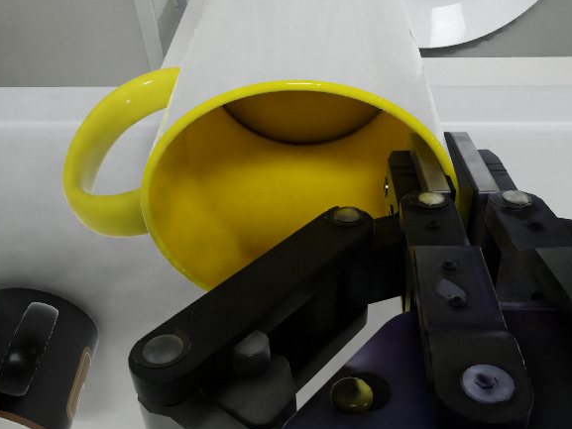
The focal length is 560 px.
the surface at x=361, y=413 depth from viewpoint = 74 mm.
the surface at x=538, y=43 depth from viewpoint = 446 mm.
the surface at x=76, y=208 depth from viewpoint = 165 mm.
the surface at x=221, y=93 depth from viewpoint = 123 mm.
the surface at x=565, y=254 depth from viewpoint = 95 mm.
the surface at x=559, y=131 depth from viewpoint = 271 mm.
